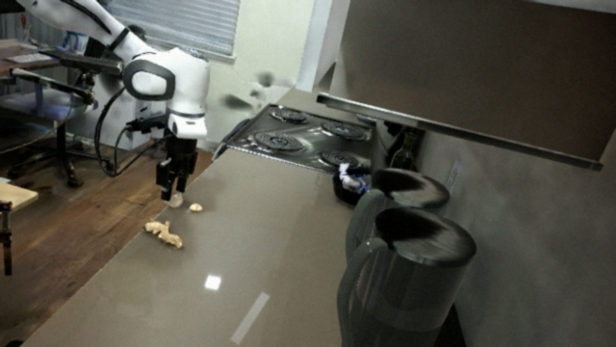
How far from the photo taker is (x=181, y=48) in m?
0.976

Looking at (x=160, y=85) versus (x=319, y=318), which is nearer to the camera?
(x=319, y=318)

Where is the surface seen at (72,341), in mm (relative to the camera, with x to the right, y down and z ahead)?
(-350, 250, 652)

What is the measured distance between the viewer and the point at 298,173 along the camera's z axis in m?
1.450

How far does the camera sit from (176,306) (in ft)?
2.515

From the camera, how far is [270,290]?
0.862m

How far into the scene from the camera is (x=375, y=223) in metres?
0.658

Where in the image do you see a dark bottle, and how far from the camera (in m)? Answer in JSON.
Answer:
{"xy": [404, 155], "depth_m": 1.362}

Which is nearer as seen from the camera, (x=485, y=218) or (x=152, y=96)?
(x=485, y=218)

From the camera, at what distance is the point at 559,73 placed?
1.416ft

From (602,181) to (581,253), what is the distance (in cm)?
7.5

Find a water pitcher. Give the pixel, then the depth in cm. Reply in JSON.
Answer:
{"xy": [397, 317], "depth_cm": 64.0}

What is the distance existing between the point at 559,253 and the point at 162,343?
572 millimetres

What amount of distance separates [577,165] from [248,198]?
88.2 centimetres

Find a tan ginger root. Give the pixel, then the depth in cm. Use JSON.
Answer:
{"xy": [153, 228], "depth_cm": 94.2}

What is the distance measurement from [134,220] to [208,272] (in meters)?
1.973

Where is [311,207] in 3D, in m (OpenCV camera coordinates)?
(0.010, 0.097, 1.239)

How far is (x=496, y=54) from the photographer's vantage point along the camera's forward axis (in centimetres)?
43.3

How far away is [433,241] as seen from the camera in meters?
0.634
